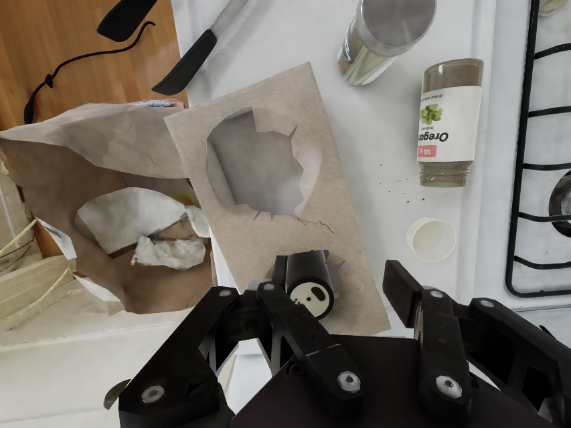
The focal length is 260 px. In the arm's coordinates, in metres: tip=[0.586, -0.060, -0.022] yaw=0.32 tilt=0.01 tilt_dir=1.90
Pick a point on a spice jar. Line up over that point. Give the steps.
Spice jar: at (449, 146)
Where the gripper would land: (327, 249)
Offset right in the picture ≈ 0.100 m
Offset up in the picture ≈ 0.082 m
Picture right, in the arm's axes = (cos(yaw), sin(yaw)) = (cos(0.32), sin(0.32)) = (0.949, 0.315)
Picture up, in the arm's axes = (-sin(yaw), cos(yaw)) = (-0.315, 0.949)
Move = offset right × picture right + offset up × picture up = 0.100 × (0.949, 0.315) + 0.082 × (-0.315, 0.949) = (0.069, 0.109) m
New position = tip + move = (0.586, -0.060) + (0.069, 0.109) = (0.655, 0.049) m
Distance to move = √(0.069² + 0.109²) = 0.129 m
Lined up to begin with (within 0.02 m)? 0.129 ≥ 0.02, so no
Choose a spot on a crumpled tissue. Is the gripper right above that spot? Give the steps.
Crumpled tissue: at (189, 256)
Where the gripper would land: (327, 249)
Offset right in the picture ≈ -0.230 m
Offset up in the picture ≈ -0.141 m
Picture right, in the arm's axes = (cos(yaw), sin(yaw)) = (cos(0.32), sin(0.32)) = (0.949, 0.315)
Picture up, in the arm's axes = (-sin(yaw), cos(yaw)) = (-0.315, 0.949)
Move = offset right × picture right + offset up × picture up = -0.230 × (0.949, 0.315) + (-0.141) × (-0.315, 0.949) = (-0.174, -0.206) m
New position = tip + move = (0.586, -0.060) + (-0.174, -0.206) = (0.412, -0.266) m
Distance to move = √((-0.174)² + (-0.206)²) = 0.270 m
Lined up (within 0.02 m)? 0.270 ≥ 0.02, so no
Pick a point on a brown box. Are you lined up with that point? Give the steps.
Brown box: at (298, 202)
Where the gripper would land: (327, 249)
Offset right in the picture ≈ -0.022 m
Offset up in the picture ≈ 0.021 m
Picture right, in the arm's axes = (cos(yaw), sin(yaw)) = (cos(0.32), sin(0.32)) = (0.949, 0.315)
Picture up, in the arm's axes = (-sin(yaw), cos(yaw)) = (-0.315, 0.949)
Move = offset right × picture right + offset up × picture up = -0.022 × (0.949, 0.315) + 0.021 × (-0.315, 0.949) = (-0.027, 0.013) m
New position = tip + move = (0.586, -0.060) + (-0.027, 0.013) = (0.559, -0.047) m
Distance to move = √((-0.027)² + 0.013²) = 0.030 m
Lined up (within 0.02 m)? 0.030 ≥ 0.02, so no
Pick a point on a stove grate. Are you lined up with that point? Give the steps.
Stove grate: at (529, 71)
Where the gripper would land: (327, 249)
Offset right in the picture ≈ 0.218 m
Offset up in the picture ≈ 0.166 m
Picture right, in the arm's axes = (cos(yaw), sin(yaw)) = (cos(0.32), sin(0.32)) = (0.949, 0.315)
Picture up, in the arm's axes = (-sin(yaw), cos(yaw)) = (-0.315, 0.949)
Move = offset right × picture right + offset up × picture up = 0.218 × (0.949, 0.315) + 0.166 × (-0.315, 0.949) = (0.155, 0.226) m
New position = tip + move = (0.586, -0.060) + (0.155, 0.226) = (0.741, 0.166) m
Distance to move = √(0.155² + 0.226²) = 0.274 m
Lined up (within 0.02 m)? 0.274 ≥ 0.02, so no
